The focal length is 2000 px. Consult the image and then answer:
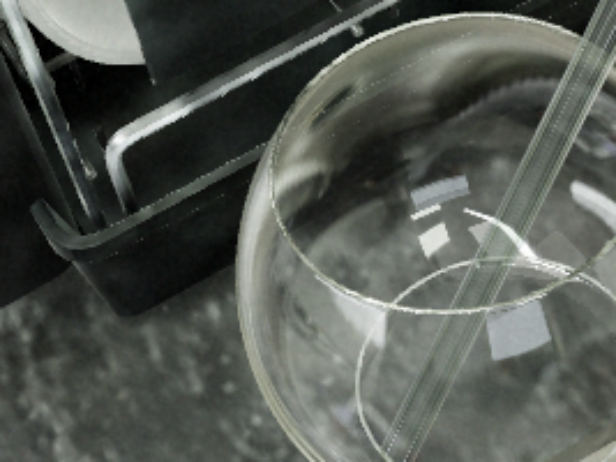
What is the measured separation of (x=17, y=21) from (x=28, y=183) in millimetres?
72

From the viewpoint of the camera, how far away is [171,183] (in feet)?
1.901

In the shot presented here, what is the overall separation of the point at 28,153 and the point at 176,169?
0.205ft

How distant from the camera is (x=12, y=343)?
1.878 feet

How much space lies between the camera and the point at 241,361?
0.554 meters

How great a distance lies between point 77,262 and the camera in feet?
1.755

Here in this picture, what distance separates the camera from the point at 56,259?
56.2cm

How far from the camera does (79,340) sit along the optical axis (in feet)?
1.866

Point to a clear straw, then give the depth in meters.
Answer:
[520,192], 0.475 meters

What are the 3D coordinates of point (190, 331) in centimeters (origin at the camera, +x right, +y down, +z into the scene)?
(-3.3, 2.8, 56.4)

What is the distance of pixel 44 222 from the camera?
1.761 ft

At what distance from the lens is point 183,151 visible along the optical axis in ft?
1.924

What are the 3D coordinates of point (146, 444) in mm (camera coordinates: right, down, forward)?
(-44, 58, 543)
